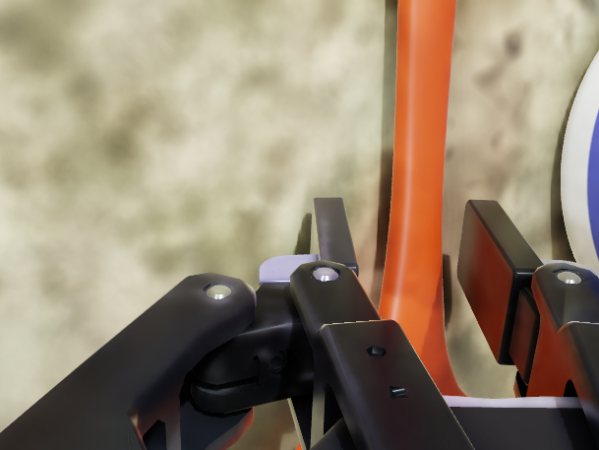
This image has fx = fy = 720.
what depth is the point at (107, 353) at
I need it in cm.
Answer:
Roughly 10.4 cm.
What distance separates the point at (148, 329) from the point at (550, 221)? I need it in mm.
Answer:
Roughly 133 mm.
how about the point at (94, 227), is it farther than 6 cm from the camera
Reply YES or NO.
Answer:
YES.
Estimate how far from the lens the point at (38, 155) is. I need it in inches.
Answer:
Roughly 5.9 in.
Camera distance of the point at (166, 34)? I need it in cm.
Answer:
Roughly 15.6 cm.
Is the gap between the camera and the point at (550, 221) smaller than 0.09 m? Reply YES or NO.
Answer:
NO.
